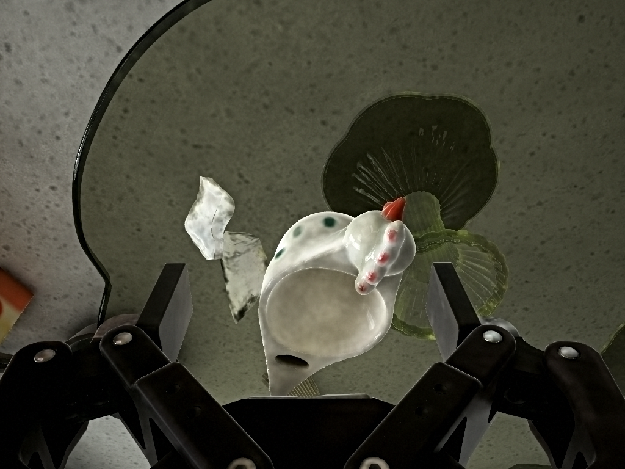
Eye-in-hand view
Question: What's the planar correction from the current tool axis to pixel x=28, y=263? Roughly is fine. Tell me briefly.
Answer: Move 19cm to the left and 8cm down.

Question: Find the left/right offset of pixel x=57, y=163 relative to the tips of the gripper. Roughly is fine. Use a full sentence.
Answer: Compared with the fingertips, pixel x=57, y=163 sits off to the side by 15cm to the left.

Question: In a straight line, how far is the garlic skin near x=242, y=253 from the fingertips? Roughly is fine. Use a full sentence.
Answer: The garlic skin near x=242, y=253 is located 3cm from the end effector's fingertips.

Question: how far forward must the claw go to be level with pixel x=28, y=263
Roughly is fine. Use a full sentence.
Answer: Along the tool axis, pixel x=28, y=263 sits beyond the tool tip by 13cm.

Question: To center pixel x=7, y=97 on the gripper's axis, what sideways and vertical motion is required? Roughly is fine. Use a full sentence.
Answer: To center pixel x=7, y=97 on the tool axis, the gripper moves 17cm to the left and 4cm up.

